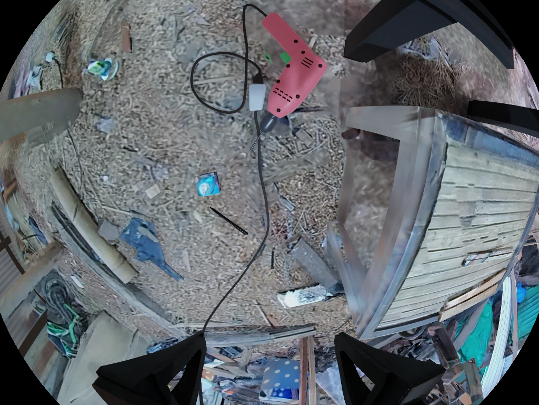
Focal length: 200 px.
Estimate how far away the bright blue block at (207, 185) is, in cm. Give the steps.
Actual size: about 5.8 cm
Edge pixels: (205, 173), (210, 195)
Size in pixels = sqrt((210 - 205)^2 + (195 - 173)^2) = 23 px
Depth = focal length * actual size / size in pixels = 200 * 5.8 / 23 = 50.4 cm
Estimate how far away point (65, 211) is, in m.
0.492
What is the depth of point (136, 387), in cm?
4.0
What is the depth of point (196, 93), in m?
0.420
